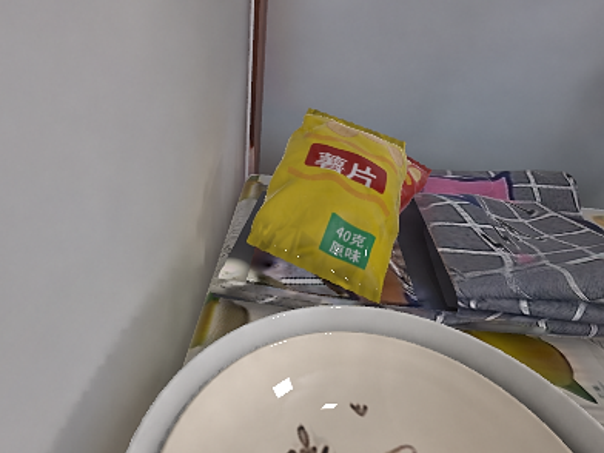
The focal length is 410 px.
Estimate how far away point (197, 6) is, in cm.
29.1
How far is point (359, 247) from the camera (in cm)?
31.4
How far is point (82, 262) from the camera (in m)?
0.17
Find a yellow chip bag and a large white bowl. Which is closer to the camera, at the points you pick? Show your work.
Yellow chip bag: pixel (345, 218), depth ~ 31.4 cm
Large white bowl: pixel (586, 441), depth ~ 17.8 cm
Compare the depths: 17.8 < 31.4
Answer: large white bowl
